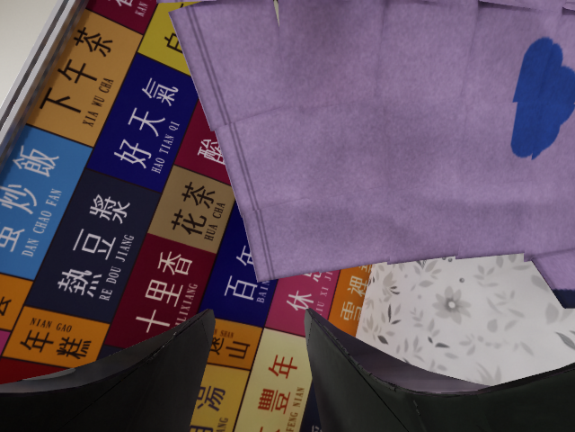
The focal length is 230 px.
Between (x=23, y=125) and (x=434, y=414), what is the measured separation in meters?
0.743

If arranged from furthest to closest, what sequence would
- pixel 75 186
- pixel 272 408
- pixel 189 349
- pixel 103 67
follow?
pixel 272 408 > pixel 103 67 > pixel 75 186 > pixel 189 349

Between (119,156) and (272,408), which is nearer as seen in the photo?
(119,156)

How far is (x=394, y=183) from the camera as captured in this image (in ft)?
0.774

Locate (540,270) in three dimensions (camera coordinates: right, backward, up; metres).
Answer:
(0.267, -0.267, -0.058)

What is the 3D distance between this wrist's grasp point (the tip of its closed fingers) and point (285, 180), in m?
0.132

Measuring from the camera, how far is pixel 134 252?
49.8cm

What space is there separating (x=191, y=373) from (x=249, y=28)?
228mm

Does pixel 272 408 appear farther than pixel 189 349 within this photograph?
Yes

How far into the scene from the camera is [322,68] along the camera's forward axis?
0.198m

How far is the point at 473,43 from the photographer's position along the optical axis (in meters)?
0.215

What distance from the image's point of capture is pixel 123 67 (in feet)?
1.712

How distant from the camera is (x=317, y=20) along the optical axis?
18.6 cm

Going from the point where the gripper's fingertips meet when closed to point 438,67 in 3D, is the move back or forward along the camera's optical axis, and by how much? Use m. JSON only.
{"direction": "forward", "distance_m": 0.097}

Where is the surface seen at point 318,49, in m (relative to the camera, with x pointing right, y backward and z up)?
(0.024, -0.193, 0.136)

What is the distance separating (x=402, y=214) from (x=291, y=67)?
0.172 m

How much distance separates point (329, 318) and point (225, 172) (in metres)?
0.472

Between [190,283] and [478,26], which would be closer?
[478,26]

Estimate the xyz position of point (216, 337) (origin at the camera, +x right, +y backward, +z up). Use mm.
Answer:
(-170, -541, -286)

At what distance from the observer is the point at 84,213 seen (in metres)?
0.475

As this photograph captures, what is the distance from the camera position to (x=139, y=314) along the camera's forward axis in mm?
491

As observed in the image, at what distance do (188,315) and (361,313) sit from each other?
1.492ft

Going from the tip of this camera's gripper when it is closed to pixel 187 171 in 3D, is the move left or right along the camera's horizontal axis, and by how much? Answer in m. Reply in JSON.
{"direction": "left", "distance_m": 0.229}

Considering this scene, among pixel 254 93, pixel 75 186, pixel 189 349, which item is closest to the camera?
pixel 189 349

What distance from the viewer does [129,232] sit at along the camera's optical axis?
49.9cm

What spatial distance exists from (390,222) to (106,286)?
1.859 ft

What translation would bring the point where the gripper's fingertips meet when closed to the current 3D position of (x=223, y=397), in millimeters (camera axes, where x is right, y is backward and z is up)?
(-139, -422, -381)
